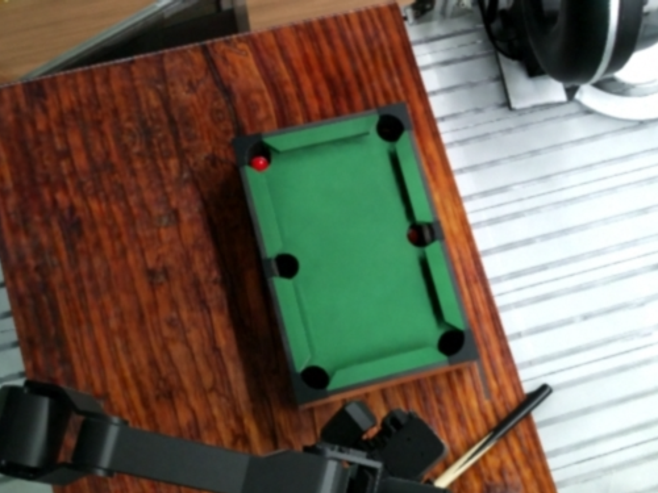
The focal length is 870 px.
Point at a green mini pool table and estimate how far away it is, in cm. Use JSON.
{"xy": [362, 293], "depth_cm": 109.4}
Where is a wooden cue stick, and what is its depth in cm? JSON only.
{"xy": [444, 480], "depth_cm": 109.7}
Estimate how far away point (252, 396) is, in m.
1.11
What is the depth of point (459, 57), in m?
1.24
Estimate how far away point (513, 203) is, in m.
1.20
